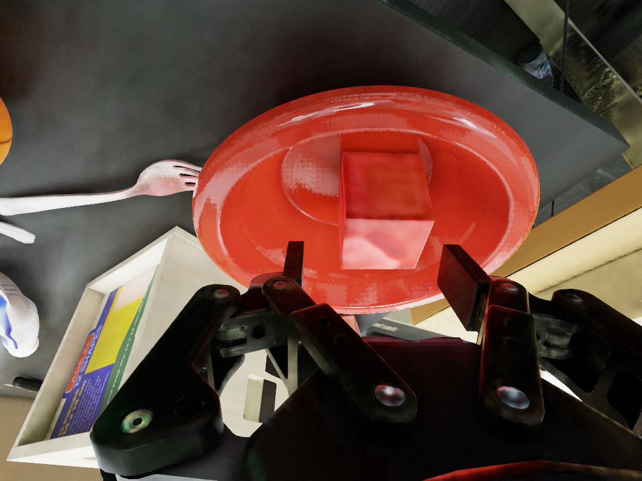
nearest to gripper (the silver fork at (x=155, y=174) | the red block at (x=397, y=199)) ... red block
the point at (x=558, y=161) in-plane TCP correction (centimeters; use signs: + is right and down) ... [+11.9, -3.3]
gripper tip distance to the point at (x=611, y=274) (centimeters) ... 18.9
the point at (x=489, y=219) L-R distance from jaws (centimeters; use signs: + is right) ... +6.7
the point at (x=489, y=219) depth along approach from the jaw tips (centimeters) ... 2.6
